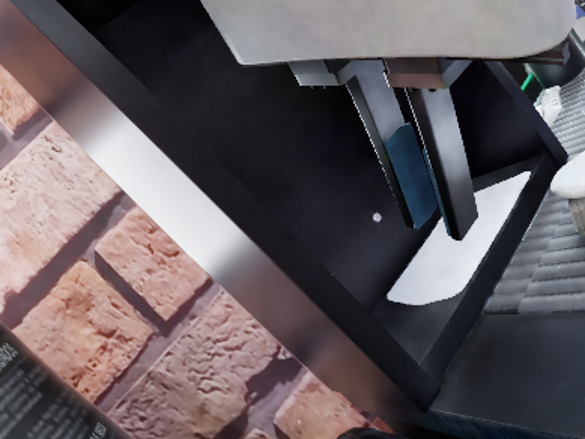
Estimate, in the real 3D scene, the distance from pixel (269, 27) to pixel (501, 80).
1. 6.7 inches 2. 13.5 inches
Answer:
1.
Can you tell if pixel (269, 27) is more than 20 inches away from the camera?
1. No 2. Yes
Answer:
1.
Which is at less depth: pixel (284, 244) or pixel (354, 256)?
1. pixel (284, 244) 2. pixel (354, 256)
Answer:
1.
Which of these two is further from the camera: pixel (501, 80), pixel (372, 202)?
1. pixel (501, 80) 2. pixel (372, 202)
Answer:
2.
Give the depth of pixel (292, 122) relative to the camera.
1. 12.7 inches 2. 17.9 inches
Answer:
1.
Tell me the distance between pixel (561, 121) and pixel (292, 122).
1. 8.6 inches 2. 2.1 inches 3. 4.3 inches
Answer:
1.
Find out if pixel (561, 121) is farther than 10 inches from the camera
1. Yes 2. No
Answer:
1.
Distance, pixel (372, 202) to pixel (284, 244)?
1. 10.0 inches 2. 5.5 inches 3. 18.3 inches
Answer:
2.
